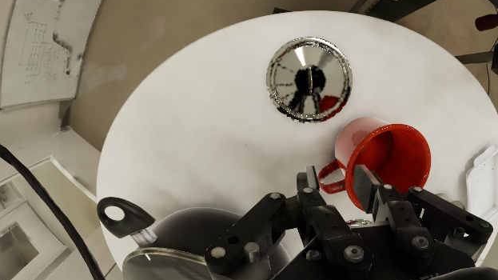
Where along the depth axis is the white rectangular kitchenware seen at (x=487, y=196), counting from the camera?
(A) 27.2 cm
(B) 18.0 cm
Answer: A
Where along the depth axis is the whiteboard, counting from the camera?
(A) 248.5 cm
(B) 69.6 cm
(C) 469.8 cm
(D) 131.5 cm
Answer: B
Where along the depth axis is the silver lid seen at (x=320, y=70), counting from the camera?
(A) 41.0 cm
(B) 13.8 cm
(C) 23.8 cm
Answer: C
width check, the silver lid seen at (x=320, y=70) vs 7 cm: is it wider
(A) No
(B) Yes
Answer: B
